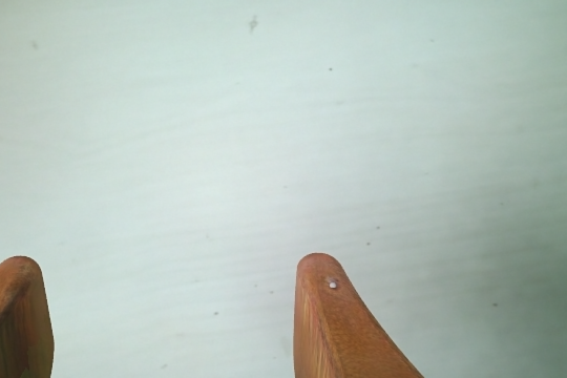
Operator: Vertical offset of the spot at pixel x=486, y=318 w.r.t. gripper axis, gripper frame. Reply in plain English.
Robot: You need 10.7 centimetres down.
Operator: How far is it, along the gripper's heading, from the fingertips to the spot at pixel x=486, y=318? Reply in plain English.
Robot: About 11.5 centimetres along the axis.
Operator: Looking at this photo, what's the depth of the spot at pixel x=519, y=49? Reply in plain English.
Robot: Estimated at 29.2 centimetres.
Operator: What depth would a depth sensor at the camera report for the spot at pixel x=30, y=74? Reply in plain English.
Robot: Close to 28.9 centimetres.
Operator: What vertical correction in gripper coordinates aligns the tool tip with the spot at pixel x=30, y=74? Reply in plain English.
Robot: The up/down offset of the spot at pixel x=30, y=74 from the tool axis, in the gripper's frame, is 2.5 centimetres down.
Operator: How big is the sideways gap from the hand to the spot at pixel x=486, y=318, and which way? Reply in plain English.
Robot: Roughly 11.6 centimetres to the right for the spot at pixel x=486, y=318.
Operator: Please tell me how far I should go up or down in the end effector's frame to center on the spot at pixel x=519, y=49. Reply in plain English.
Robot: The TCP, moving up or down in the gripper's own frame to center on the spot at pixel x=519, y=49, needs to go 1.7 centimetres down.
